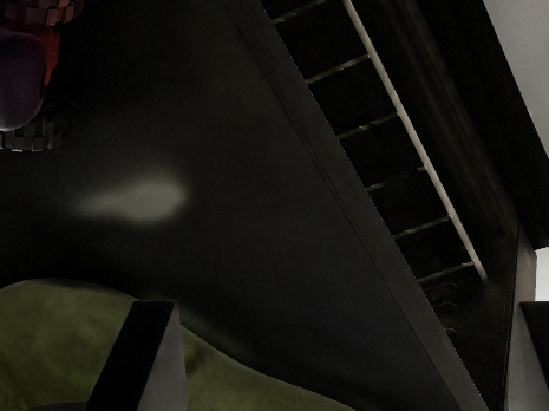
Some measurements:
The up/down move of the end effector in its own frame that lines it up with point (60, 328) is 7 centimetres down.
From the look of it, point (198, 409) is 30 centimetres from the camera.
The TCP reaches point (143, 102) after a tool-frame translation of 6 centimetres left, 1 centimetre up and 13 centimetres forward.
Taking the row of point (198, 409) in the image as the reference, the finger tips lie above it.
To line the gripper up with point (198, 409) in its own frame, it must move 9 centimetres down.
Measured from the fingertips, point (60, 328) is 17 centimetres away.
